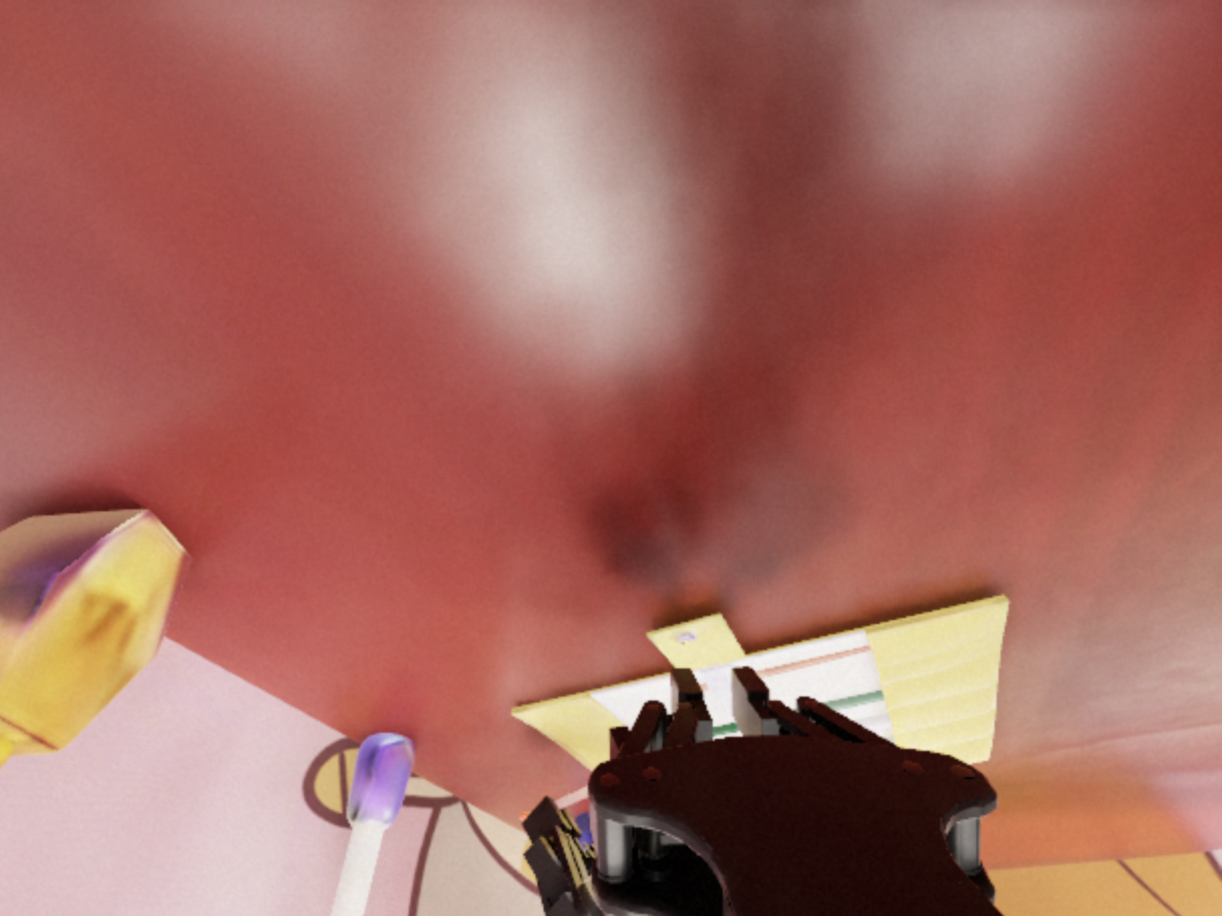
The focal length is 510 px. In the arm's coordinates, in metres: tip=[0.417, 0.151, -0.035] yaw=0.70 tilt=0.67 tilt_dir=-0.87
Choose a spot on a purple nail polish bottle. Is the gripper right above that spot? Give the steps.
Purple nail polish bottle: pixel (381, 802)
Where the gripper would land: (697, 626)
Error right in the picture ≈ -0.155 m
Error up in the picture ≈ -0.118 m
Picture right, in the arm's axes = (cos(yaw), sin(yaw)) = (cos(0.70), sin(0.70)) = (0.765, 0.644)
Picture up, in the arm's axes = (-sin(yaw), cos(yaw)) = (-0.644, 0.765)
Move = error right × picture right + error up × picture up = -0.155 × (0.765, 0.644) + (-0.118) × (-0.644, 0.765) = (-0.043, -0.190) m
New position = tip + move = (0.417, 0.151) + (-0.043, -0.190) = (0.374, -0.039) m
Length of the move = √((-0.043)² + (-0.190)²) = 0.195 m
Lined up (within 0.02 m)? 0.195 ≥ 0.02, so no
